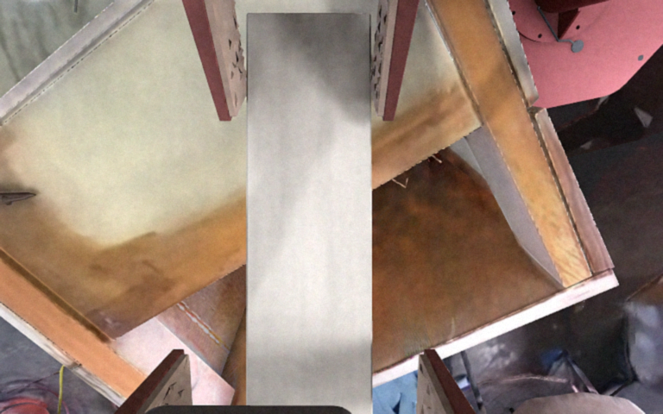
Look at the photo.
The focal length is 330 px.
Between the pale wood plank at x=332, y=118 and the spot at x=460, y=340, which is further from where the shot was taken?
spot at x=460, y=340
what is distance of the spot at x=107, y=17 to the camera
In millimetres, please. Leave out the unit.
172
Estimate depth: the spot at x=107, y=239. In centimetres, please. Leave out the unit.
22.9
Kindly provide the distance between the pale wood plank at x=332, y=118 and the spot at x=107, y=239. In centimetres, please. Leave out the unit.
20.1
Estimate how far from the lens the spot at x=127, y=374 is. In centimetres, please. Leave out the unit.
27.4
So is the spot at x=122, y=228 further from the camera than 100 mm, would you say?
Yes.
